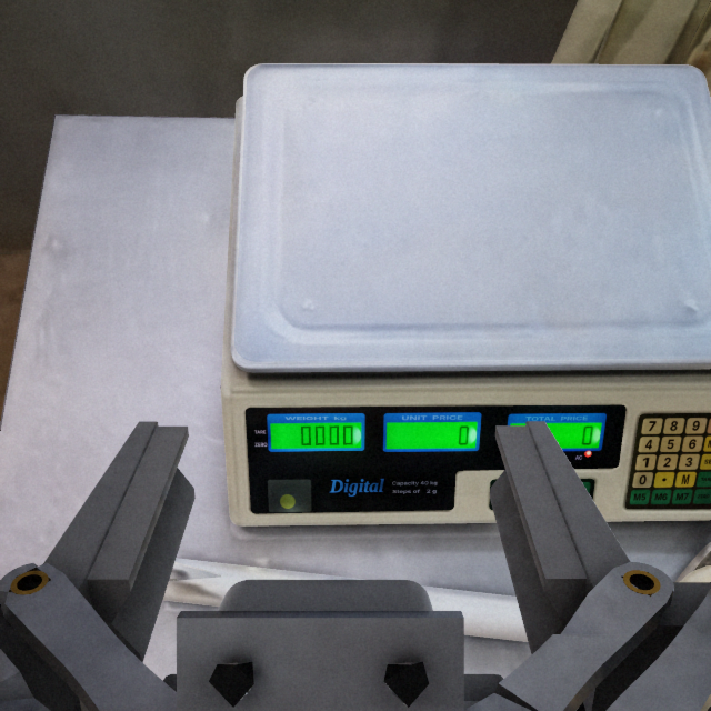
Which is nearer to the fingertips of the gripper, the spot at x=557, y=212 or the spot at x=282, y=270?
spot at x=282, y=270
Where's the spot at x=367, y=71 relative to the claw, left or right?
right
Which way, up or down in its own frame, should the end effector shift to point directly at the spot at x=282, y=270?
down
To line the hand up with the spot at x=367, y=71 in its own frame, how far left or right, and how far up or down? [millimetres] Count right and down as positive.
12, -56
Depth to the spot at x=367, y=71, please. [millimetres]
561
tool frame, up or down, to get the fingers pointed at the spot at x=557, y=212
down
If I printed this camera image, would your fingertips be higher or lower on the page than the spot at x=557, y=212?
lower
